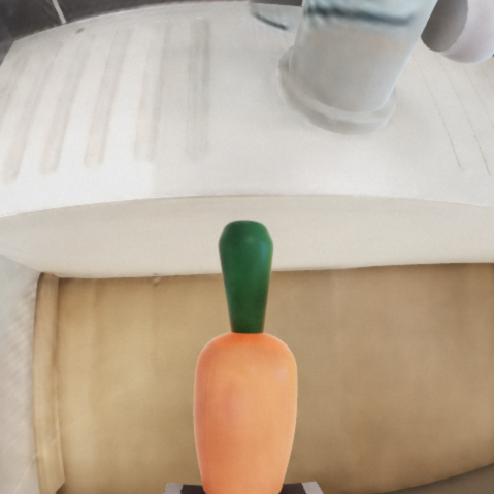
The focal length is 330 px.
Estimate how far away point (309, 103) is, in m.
0.101
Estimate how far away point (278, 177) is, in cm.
10.3
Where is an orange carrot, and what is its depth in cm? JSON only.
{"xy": [236, 456], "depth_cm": 7.7}
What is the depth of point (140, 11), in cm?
12.1
